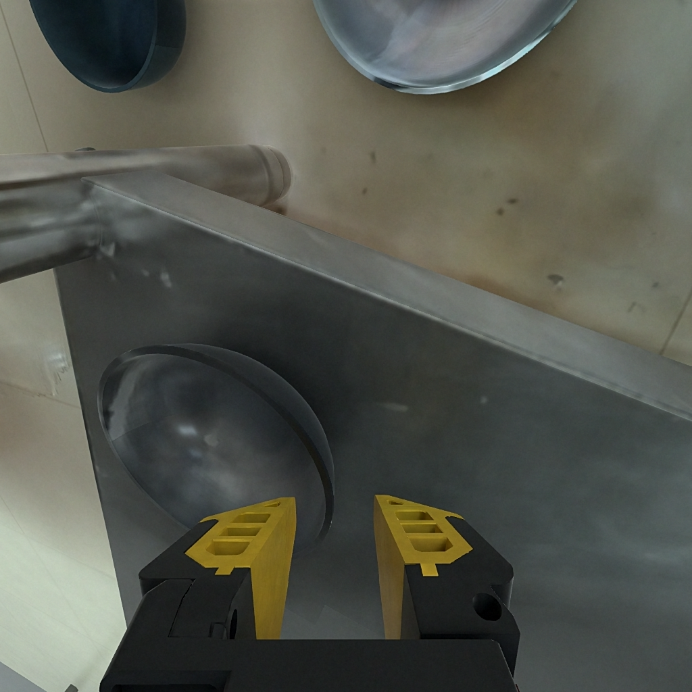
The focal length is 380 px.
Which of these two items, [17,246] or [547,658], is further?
[547,658]

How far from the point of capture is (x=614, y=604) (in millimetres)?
168

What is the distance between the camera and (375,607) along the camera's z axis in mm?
239

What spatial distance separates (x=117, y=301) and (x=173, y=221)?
6.3 centimetres

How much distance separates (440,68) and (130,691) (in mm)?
316

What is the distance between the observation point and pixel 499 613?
0.267ft

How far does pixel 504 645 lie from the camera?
76 mm

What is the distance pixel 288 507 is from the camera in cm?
13.8

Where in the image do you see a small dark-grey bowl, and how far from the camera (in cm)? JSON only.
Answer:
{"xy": [200, 404], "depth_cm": 20.0}

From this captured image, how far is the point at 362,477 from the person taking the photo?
0.188 meters

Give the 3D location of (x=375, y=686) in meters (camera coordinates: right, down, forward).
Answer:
(0.005, 0.055, 0.062)

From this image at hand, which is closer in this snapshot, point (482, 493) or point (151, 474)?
point (482, 493)

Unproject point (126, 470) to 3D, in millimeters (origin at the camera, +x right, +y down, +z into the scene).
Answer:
(-110, 62, 191)

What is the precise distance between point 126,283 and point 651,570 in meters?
0.261

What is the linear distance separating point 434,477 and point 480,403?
0.047 metres

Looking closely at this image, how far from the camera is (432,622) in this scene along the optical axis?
0.077 m

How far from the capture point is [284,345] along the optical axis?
0.167m

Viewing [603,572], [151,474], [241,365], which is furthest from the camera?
[151,474]
